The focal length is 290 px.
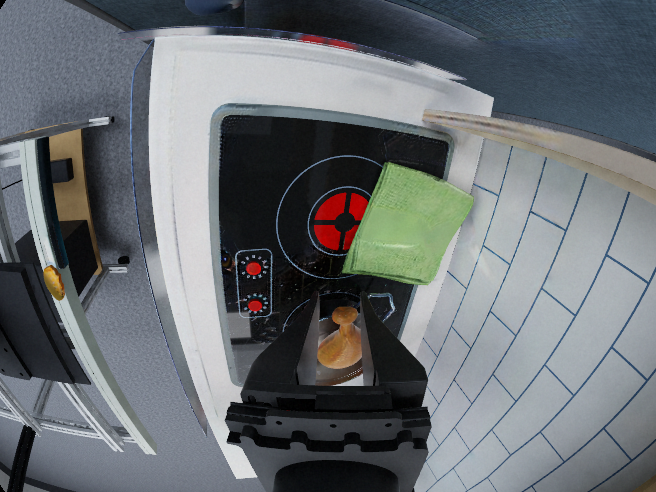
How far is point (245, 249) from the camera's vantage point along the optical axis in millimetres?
219

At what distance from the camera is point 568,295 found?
0.155 meters

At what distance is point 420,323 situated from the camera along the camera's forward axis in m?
0.324

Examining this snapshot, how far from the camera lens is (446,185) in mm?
232

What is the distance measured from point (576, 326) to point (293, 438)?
196mm

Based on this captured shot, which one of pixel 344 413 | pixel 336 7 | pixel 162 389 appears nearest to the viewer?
pixel 344 413

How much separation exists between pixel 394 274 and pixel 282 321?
11.3cm

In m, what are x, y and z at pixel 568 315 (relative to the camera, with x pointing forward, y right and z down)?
(0.154, 0.171, 0.050)

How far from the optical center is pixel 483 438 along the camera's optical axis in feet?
0.723

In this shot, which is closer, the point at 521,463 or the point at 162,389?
the point at 521,463

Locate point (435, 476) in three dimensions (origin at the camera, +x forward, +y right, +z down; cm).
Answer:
(28.6, 13.8, 31.1)

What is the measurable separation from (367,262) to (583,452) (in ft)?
0.805

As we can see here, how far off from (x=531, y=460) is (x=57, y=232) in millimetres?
447

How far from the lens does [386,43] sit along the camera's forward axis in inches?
14.62

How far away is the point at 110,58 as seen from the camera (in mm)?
532

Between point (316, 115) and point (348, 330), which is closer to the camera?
point (316, 115)

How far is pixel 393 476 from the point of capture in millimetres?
93
